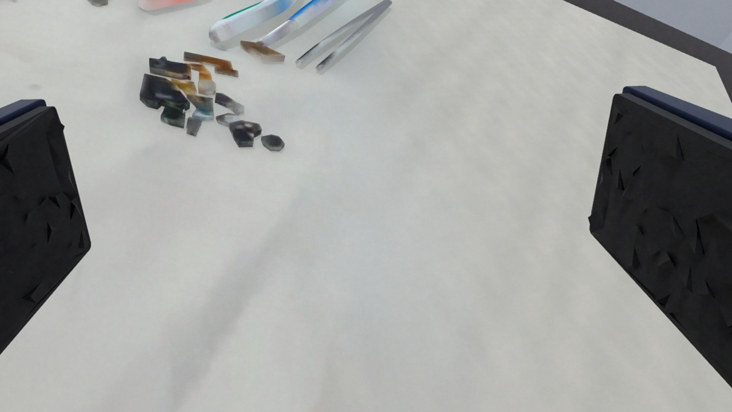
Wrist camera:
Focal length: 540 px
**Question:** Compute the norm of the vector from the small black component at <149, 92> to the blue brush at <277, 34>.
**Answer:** 9.1 cm.

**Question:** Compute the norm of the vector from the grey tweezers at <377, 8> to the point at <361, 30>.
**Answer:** 4.0 cm.

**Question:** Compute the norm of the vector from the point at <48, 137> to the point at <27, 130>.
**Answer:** 0.6 cm.

